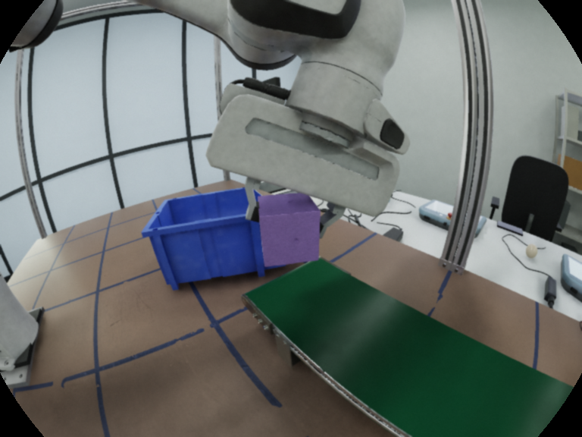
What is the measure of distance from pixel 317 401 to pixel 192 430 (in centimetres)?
16.1

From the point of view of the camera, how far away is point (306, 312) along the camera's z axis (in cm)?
28.1

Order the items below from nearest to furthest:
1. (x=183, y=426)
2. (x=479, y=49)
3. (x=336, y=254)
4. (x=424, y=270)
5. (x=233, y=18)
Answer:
(x=233, y=18)
(x=183, y=426)
(x=479, y=49)
(x=424, y=270)
(x=336, y=254)

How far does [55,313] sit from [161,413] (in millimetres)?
403

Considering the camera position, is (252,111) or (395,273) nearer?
(252,111)

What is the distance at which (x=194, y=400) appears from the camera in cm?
21.1

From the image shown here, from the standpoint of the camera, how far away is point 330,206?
0.251 m

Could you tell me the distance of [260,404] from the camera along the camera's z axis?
0.215 m

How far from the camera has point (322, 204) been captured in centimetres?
105.9

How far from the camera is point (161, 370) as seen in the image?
24.6 centimetres

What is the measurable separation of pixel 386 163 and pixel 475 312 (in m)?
0.349

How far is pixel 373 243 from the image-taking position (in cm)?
56.4

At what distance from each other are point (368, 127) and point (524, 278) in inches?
29.61

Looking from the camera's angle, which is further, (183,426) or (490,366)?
(183,426)

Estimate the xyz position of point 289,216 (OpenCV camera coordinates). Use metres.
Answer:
(-0.002, -0.002, 0.217)

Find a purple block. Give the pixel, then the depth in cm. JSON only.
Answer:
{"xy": [298, 225], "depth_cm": 22.3}

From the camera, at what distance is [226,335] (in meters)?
0.322

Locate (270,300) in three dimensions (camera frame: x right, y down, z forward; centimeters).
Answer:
(-2.8, 11.5, 30.4)
